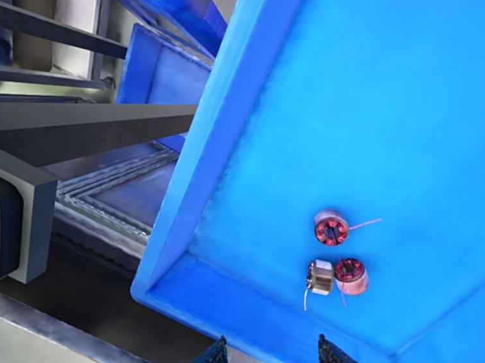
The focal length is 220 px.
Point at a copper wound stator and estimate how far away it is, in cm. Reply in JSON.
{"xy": [321, 284], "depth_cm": 23.6}
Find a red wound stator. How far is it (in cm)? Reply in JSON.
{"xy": [331, 237], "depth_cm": 23.1}
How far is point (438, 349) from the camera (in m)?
0.263
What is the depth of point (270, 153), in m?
0.229
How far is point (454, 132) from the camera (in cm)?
20.2
